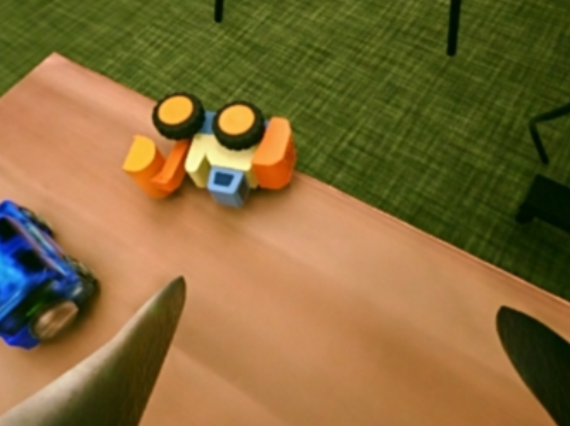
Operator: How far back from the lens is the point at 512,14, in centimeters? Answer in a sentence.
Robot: The depth of the point at 512,14 is 90.6cm.
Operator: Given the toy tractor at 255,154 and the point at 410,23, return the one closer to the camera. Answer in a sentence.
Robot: Weighing the toy tractor at 255,154 against the point at 410,23 for camera distance, the nearer is the toy tractor at 255,154.
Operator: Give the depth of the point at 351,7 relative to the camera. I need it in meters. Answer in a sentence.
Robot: The depth of the point at 351,7 is 0.985m.
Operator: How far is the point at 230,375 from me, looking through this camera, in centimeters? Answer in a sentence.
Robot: The point at 230,375 lies at roughly 24.5cm from the camera.
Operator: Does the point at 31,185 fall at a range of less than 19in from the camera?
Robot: yes
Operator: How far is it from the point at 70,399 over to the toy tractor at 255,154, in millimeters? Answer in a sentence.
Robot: Measured in 3D, the distance from the point at 70,399 to the toy tractor at 255,154 is 194mm.
